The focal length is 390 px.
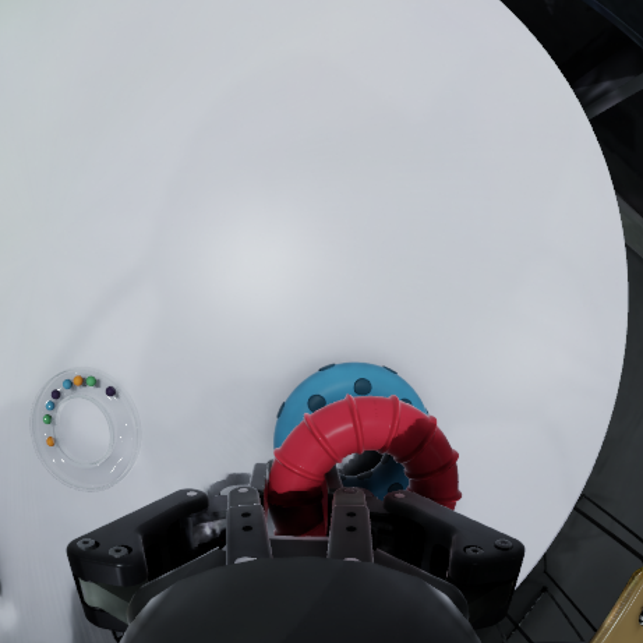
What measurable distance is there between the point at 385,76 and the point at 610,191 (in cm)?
21.0

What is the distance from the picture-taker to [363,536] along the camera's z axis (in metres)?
0.10

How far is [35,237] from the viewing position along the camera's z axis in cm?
22.8

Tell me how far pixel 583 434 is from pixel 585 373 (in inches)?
1.93

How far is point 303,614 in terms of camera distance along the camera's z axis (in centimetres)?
3.8

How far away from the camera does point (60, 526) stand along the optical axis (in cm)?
21.8

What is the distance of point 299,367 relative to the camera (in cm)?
24.1

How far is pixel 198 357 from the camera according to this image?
23.5 cm

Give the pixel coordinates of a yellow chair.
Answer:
(621, 642)

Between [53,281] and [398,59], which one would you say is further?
[398,59]

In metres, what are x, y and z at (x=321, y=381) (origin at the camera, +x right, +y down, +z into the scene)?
(0.000, 0.033, 0.216)

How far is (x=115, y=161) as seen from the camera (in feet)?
0.78

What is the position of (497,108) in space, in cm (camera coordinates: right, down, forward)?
(13.9, -17.5, 26.6)

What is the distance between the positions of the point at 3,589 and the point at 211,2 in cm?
53.6

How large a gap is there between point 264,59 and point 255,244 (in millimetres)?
150

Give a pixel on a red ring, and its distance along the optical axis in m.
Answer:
(367, 423), 0.162 m

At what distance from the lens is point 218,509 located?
0.13m

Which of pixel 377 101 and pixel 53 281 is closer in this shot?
pixel 53 281

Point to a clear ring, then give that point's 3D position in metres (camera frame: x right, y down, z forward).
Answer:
[77, 479], at (-0.155, 0.094, 0.201)

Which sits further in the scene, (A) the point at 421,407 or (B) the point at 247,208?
(B) the point at 247,208
